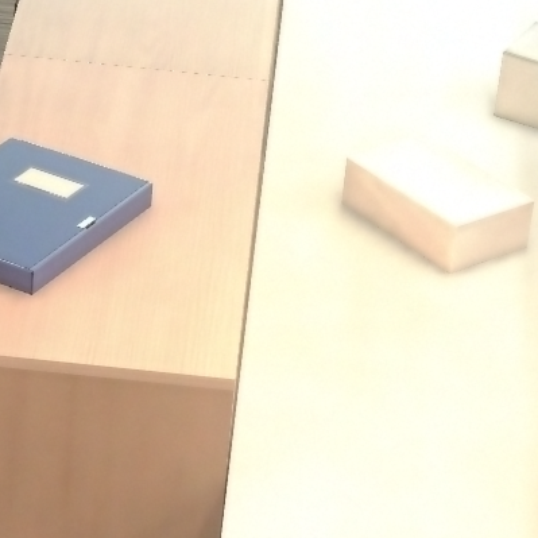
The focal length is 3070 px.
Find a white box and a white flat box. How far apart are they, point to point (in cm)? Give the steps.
White box: pixel (530, 82), depth: about 497.8 cm
White flat box: pixel (473, 231), depth: about 457.1 cm
Offset in the image plane: about 30.6 cm
Depth offset = 497.8 - 457.1 = 40.7 cm
Total distance = sqrt(offset in the image plane^2 + depth offset^2) = sqrt(30.6^2 + 40.7^2) = 50.9 cm
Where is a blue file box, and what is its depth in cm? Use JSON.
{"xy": [70, 204], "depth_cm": 427.6}
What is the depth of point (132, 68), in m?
4.740
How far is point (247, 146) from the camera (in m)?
4.553
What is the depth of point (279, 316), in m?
4.442
